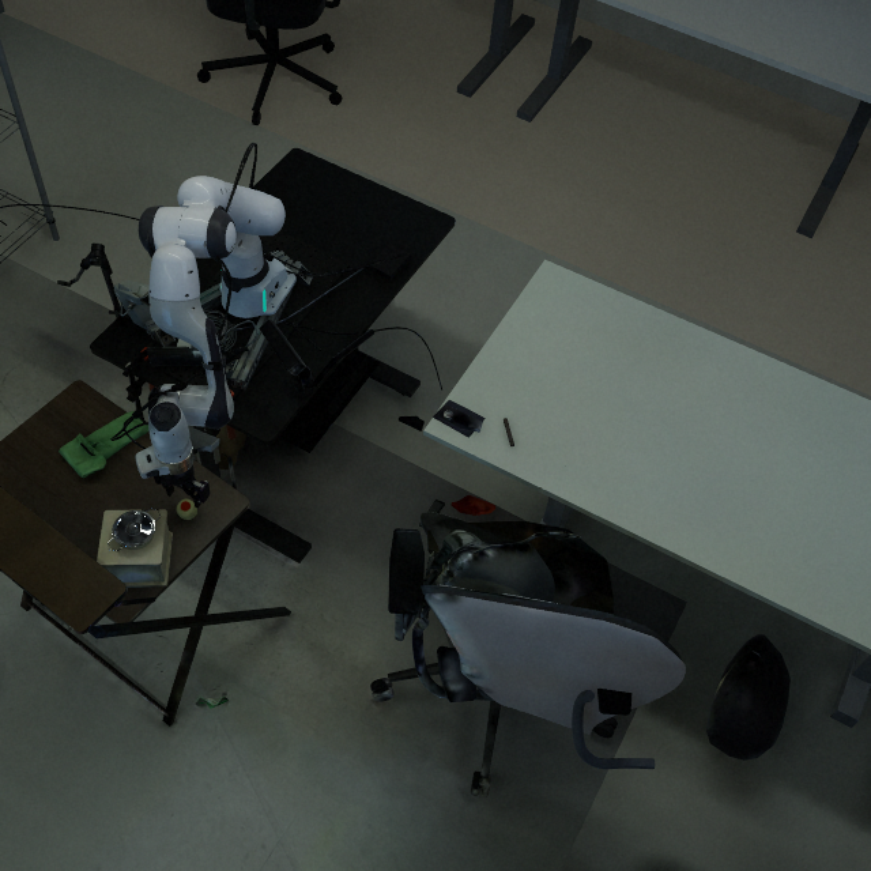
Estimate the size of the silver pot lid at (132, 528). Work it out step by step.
Actual span ≈ 9.9 cm
Opposite edges: (111, 528), (154, 528)
Apparent span = 154 - 111 = 43 px
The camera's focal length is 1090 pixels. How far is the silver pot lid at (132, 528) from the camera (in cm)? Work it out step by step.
Depth = focal length × actual span / apparent span = 1090 × 9.9 / 43 = 251.0 cm
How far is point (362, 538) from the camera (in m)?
3.549
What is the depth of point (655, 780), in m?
3.158
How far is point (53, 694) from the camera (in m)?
3.183
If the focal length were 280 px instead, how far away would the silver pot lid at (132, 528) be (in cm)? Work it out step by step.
Depth = focal length × actual span / apparent span = 280 × 9.9 / 43 = 64.5 cm
